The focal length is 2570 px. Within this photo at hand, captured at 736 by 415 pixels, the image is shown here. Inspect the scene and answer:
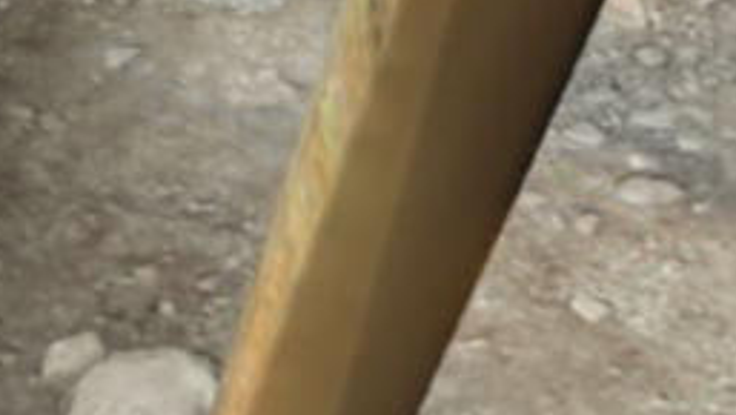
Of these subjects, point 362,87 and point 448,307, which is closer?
point 362,87

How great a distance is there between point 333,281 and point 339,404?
39 mm

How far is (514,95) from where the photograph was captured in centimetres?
38.2

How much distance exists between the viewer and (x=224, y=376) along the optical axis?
1.482 feet

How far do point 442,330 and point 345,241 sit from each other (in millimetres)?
49

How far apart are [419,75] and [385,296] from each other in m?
0.058

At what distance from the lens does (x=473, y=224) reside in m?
0.408

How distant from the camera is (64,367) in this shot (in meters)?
0.727

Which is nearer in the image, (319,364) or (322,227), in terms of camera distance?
(322,227)

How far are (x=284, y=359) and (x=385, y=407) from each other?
0.113 ft

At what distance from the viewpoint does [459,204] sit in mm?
399

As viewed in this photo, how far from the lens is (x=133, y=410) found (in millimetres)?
693

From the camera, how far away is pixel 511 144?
1.293ft

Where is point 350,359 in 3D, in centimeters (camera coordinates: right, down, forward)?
(-0.3, 2.5, 42.0)

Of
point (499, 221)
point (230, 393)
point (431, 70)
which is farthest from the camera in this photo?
point (230, 393)

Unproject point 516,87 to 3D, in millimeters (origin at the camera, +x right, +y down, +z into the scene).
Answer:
(22, -18, 380)

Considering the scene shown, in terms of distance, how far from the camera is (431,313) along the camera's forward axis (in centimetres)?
42.5

